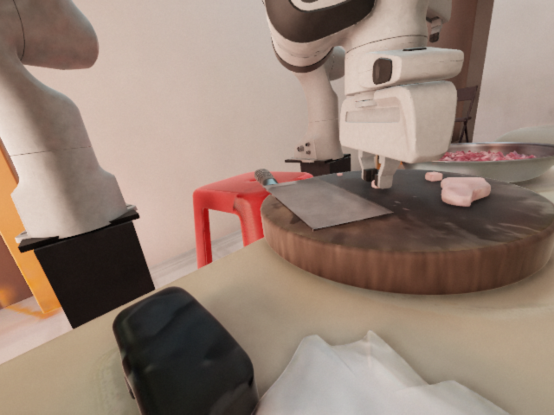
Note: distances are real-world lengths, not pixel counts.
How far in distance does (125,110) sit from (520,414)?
4.228 ft

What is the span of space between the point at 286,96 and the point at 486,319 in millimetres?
1635

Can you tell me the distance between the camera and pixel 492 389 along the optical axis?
0.385 ft

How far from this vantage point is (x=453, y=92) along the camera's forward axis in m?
0.215

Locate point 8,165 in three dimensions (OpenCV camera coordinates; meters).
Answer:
(-0.928, -0.145, 0.782)

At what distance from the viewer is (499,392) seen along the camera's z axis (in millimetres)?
116

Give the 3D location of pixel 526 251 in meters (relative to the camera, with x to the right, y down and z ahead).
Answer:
(0.183, 0.032, 0.173)

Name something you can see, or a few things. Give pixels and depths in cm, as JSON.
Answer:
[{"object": "round cutting board", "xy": [348, 253], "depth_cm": 18.8}, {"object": "black case", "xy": [181, 375], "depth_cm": 11.0}, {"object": "steel cleaver", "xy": [331, 200], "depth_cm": 29.8}]

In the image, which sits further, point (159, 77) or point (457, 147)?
point (159, 77)

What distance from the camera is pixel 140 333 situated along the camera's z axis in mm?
138

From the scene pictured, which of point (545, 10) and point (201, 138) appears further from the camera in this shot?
point (545, 10)

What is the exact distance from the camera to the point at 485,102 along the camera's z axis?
1.612m

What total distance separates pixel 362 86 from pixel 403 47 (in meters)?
0.049

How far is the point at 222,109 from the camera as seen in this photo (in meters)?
1.286

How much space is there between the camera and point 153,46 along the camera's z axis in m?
1.024

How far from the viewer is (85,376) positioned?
0.478ft

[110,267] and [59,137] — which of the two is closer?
[59,137]

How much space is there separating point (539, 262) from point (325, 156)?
703mm
